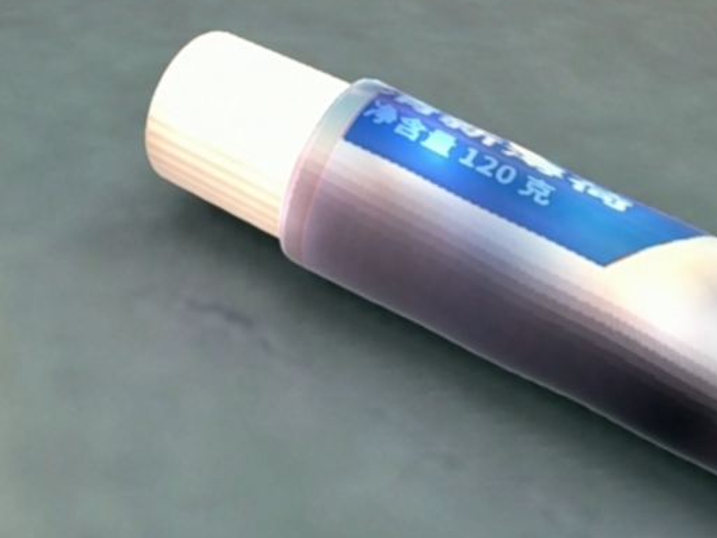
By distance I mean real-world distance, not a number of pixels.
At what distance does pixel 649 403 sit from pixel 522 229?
0.098 feet

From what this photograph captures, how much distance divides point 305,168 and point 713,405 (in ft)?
0.221

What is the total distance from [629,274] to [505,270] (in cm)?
1.7

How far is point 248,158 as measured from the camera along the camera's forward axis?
0.129 meters

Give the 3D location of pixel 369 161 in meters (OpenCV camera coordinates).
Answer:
(0.002, -0.016, 0.121)

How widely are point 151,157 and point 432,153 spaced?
5.1 centimetres

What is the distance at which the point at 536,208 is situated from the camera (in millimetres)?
117

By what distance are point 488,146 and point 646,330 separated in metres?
0.037

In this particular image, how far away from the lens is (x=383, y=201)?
0.119 m

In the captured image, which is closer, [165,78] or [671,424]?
[671,424]

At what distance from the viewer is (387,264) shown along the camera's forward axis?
0.121m

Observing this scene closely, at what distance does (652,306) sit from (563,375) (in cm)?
1.6

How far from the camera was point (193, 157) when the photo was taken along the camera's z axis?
134 mm

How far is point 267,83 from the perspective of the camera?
0.429 feet

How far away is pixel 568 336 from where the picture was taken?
113mm

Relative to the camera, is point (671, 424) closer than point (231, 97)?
Yes

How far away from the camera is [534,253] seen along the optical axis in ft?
0.374

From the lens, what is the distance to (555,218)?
116 mm

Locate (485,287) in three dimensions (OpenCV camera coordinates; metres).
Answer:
(0.018, 0.003, 0.115)

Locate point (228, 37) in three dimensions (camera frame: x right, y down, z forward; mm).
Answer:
(-23, -41, 140)
